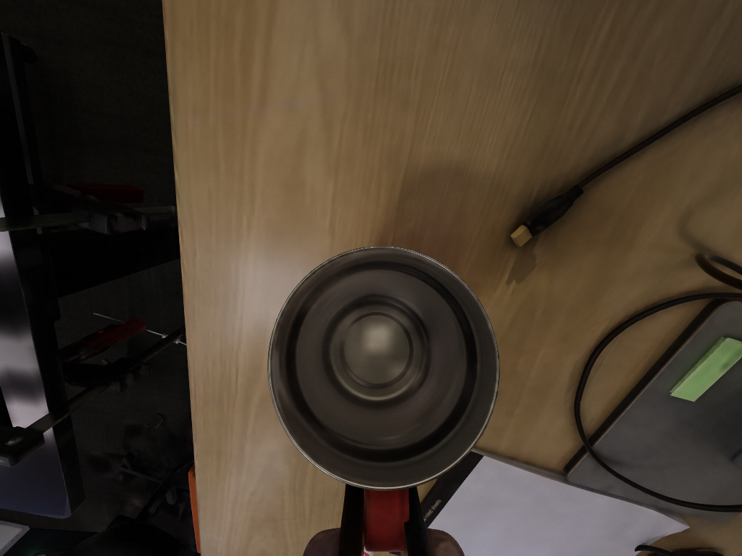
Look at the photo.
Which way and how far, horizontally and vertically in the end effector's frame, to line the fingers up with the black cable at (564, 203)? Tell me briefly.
It's 13.1 cm to the right and 13.7 cm up.
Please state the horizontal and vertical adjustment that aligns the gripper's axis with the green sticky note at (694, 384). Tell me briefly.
Move 29.3 cm to the right and 1.8 cm down.
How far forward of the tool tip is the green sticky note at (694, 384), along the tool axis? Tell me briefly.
10.6 cm.
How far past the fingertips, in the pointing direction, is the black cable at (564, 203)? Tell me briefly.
7.3 cm forward.
